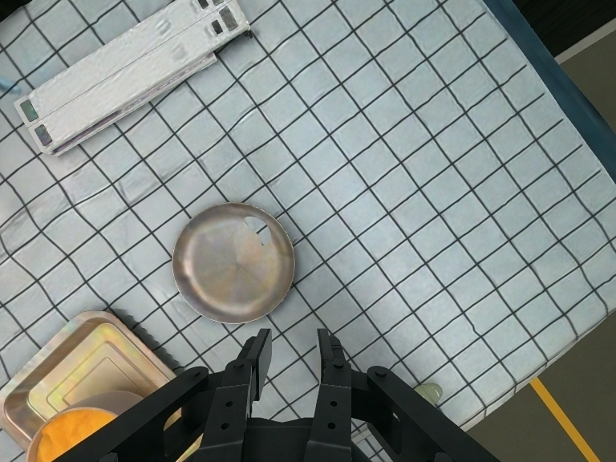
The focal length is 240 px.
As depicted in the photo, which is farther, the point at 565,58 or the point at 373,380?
the point at 565,58

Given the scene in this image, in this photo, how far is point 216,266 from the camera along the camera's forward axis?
27.4 cm

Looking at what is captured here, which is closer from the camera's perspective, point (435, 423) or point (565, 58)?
point (435, 423)

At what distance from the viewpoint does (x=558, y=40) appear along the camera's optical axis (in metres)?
0.533

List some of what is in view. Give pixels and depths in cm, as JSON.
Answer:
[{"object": "long flat white slab", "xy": [135, 70], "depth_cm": 24.9}, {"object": "metal plate", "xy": [222, 287], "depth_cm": 27.5}]

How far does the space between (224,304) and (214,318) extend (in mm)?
18

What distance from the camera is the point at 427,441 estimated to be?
76 millimetres

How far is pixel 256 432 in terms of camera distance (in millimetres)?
77

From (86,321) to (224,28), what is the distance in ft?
1.154

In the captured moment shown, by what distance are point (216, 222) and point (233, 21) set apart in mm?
213

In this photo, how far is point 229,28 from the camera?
0.246 metres

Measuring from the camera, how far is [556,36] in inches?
20.75

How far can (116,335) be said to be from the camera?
0.276 meters

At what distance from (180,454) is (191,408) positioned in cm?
1.4

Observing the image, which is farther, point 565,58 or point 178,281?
point 565,58

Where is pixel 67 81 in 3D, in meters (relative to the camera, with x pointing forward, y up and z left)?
(0.251, 0.160, 0.256)

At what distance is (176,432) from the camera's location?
0.321 ft

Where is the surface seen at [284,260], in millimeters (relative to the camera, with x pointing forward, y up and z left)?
(273, -34, 28)
